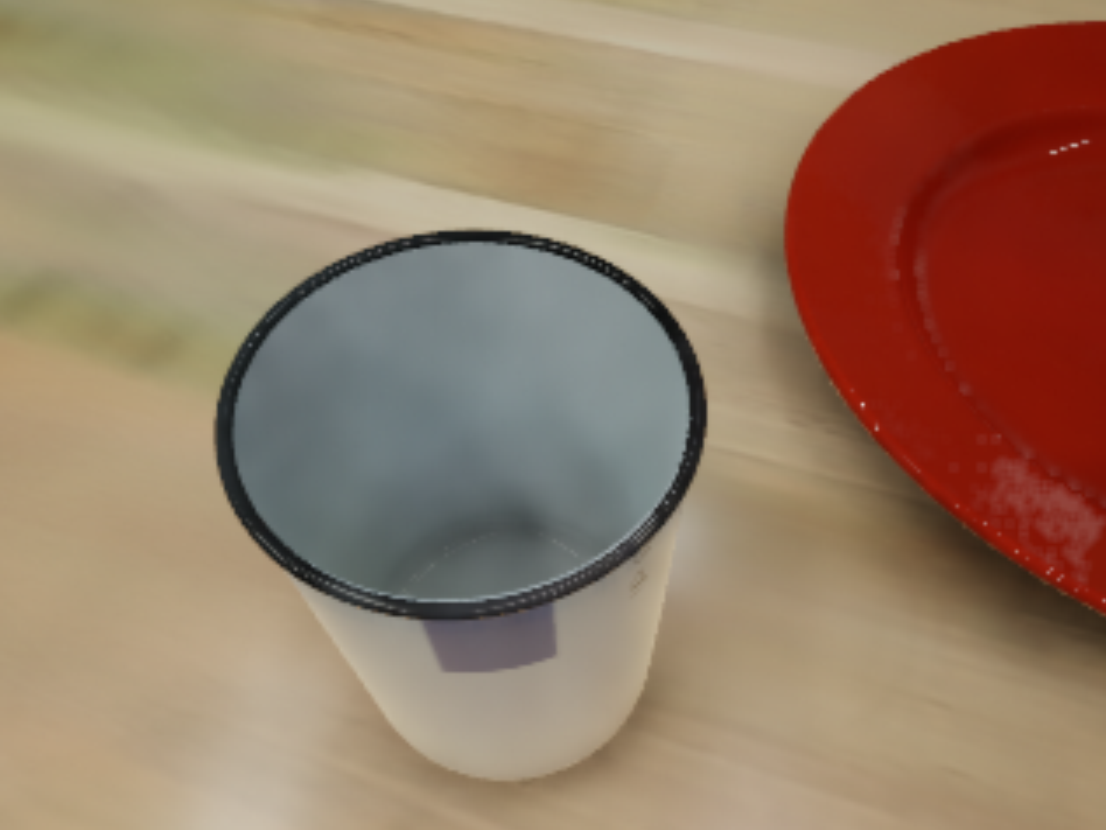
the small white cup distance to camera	19 centimeters
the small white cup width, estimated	7 centimeters
